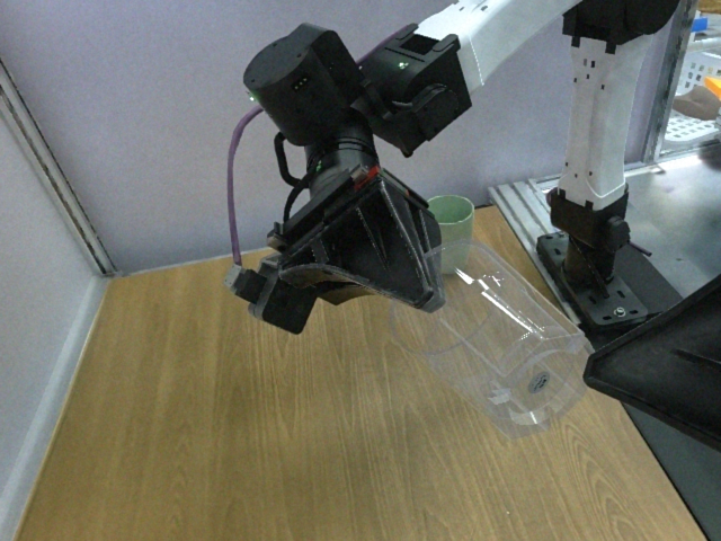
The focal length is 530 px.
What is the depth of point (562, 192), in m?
0.655
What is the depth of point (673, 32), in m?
0.856
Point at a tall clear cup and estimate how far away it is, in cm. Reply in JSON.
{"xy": [500, 364], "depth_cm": 24.9}
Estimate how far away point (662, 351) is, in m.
0.188
